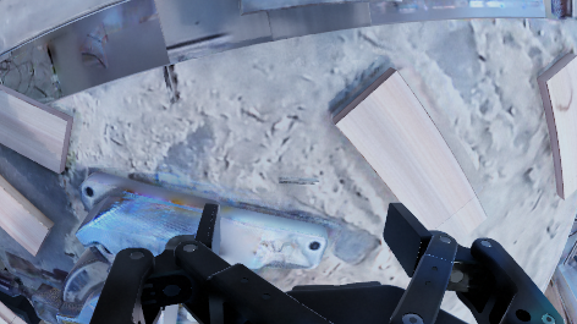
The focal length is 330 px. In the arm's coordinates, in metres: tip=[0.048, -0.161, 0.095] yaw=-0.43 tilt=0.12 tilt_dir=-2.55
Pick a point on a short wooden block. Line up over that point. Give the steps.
Short wooden block: at (564, 103)
Spot straight below the gripper: (288, 120)
Gap right in the image ≈ 0.347 m
Gap up in the image ≈ 0.056 m
Image right, in the arm's axes = (cos(yaw), sin(yaw)) = (cos(-0.43), sin(-0.43)) = (0.909, -0.417)
Image up, in the arm's axes = (-sin(yaw), cos(yaw)) = (0.417, 0.909)
Move = gap right × image right + gap up × image up = 0.347 × (0.909, -0.417) + 0.056 × (0.417, 0.909) = (0.339, -0.094) m
Goal = tip + move = (0.048, -0.161) + (0.339, -0.094) = (0.387, -0.255) m
Distance to move = √(0.339² + (-0.094)²) = 0.352 m
Already lined up (within 0.02 m)? 0.352 ≥ 0.02, so no
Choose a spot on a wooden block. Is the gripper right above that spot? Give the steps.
Wooden block: at (378, 110)
Spot straight below the gripper: (288, 120)
Gap right in the image ≈ 0.080 m
Gap up in the image ≈ 0.023 m
Image right, in the arm's axes = (cos(yaw), sin(yaw)) = (cos(-0.43), sin(-0.43)) = (0.909, -0.417)
Image up, in the arm's axes = (-sin(yaw), cos(yaw)) = (0.417, 0.909)
Move = gap right × image right + gap up × image up = 0.080 × (0.909, -0.417) + 0.023 × (0.417, 0.909) = (0.082, -0.012) m
Goal = tip + move = (0.048, -0.161) + (0.082, -0.012) = (0.130, -0.173) m
Distance to move = √(0.082² + (-0.012)²) = 0.083 m
Lined up (within 0.02 m)? 0.083 ≥ 0.02, so no
